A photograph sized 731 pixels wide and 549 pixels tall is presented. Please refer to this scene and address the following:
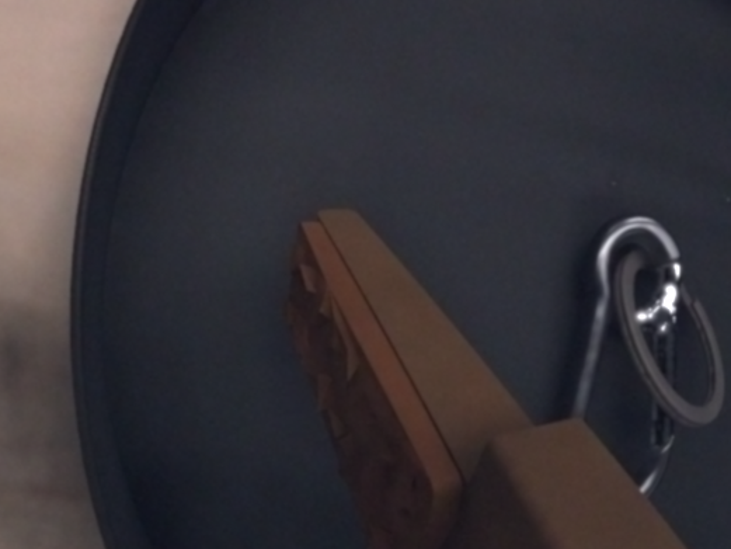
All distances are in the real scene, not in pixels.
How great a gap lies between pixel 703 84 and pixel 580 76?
0.119 ft

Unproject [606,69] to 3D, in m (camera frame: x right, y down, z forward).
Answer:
(0.046, -0.035, 0.108)

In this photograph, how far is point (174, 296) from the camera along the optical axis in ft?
0.26

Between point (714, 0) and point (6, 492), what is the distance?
0.537 feet

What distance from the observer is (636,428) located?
107 millimetres

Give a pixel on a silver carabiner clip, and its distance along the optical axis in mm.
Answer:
(651,236), 98 mm

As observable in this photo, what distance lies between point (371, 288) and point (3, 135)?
5.5cm

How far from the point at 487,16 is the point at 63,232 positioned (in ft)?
0.24

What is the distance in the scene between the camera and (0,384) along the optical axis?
0.239 feet

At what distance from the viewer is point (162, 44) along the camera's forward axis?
72 mm

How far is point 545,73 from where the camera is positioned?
4.05 inches

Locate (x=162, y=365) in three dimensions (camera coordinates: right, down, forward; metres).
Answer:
(-0.025, 0.012, 0.079)

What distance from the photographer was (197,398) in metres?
0.08

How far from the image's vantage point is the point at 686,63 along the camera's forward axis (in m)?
0.12

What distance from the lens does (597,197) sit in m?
0.10
